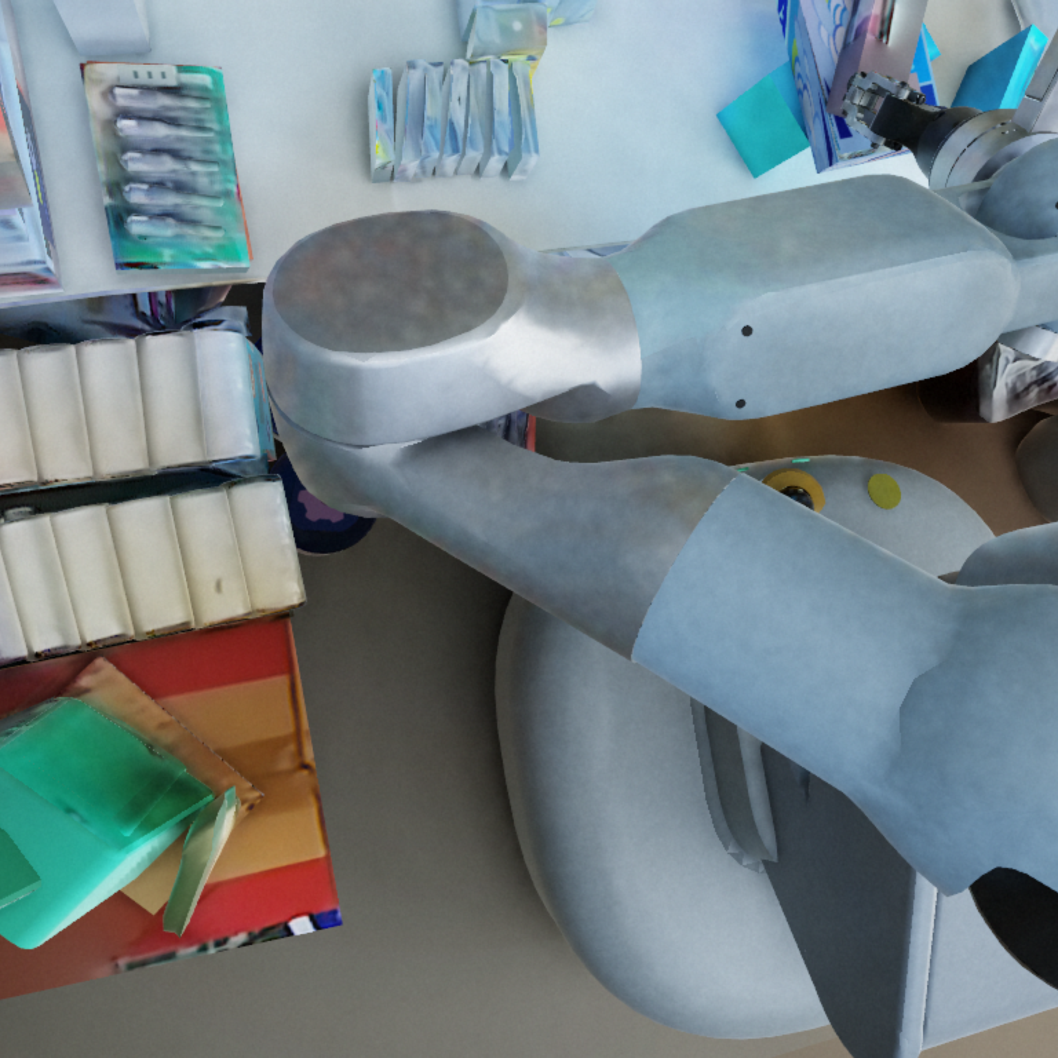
**What length does the green blister card at (148, 168) have?**
14.8 cm

**What distance is the green blister card at (148, 168) from the camera at?**
79.9 cm

**Does the green blister card at (148, 168) measure wider than 20 cm across?**
No

